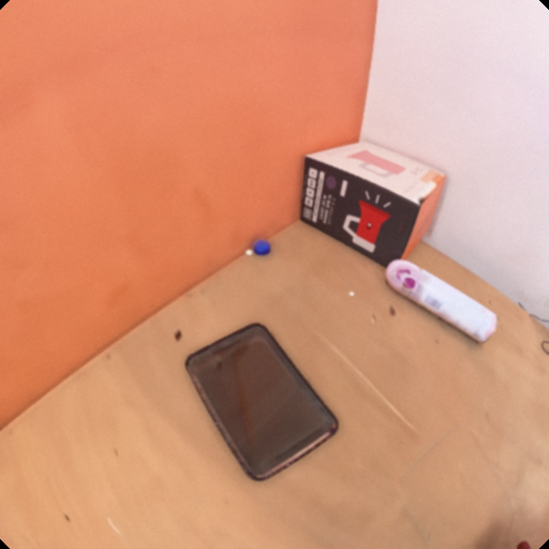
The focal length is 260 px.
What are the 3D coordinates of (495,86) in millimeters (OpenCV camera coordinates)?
(402, -341, 264)

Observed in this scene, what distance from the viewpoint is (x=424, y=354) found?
1.059 feet

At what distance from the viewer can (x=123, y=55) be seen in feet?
0.493

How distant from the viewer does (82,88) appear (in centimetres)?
14.3

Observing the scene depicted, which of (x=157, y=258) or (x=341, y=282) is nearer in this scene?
(x=157, y=258)

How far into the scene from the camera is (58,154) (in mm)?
162

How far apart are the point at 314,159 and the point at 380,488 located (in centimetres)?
49.0

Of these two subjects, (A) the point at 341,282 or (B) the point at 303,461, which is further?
(A) the point at 341,282

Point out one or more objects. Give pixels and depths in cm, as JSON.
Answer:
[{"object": "shallow dark brown tray", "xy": [273, 432], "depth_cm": 25.5}, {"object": "white cylindrical container", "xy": [451, 310], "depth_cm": 33.1}]

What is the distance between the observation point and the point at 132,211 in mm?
259

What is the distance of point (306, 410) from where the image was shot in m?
0.274

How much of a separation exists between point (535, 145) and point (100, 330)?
78.4 cm

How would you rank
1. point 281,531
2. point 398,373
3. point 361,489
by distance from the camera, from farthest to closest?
point 398,373
point 361,489
point 281,531

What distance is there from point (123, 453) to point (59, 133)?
0.339 metres

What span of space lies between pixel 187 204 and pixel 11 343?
0.290 meters

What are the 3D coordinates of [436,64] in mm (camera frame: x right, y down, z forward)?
(313, -404, 321)

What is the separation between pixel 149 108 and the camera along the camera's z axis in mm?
206

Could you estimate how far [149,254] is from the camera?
1.014ft
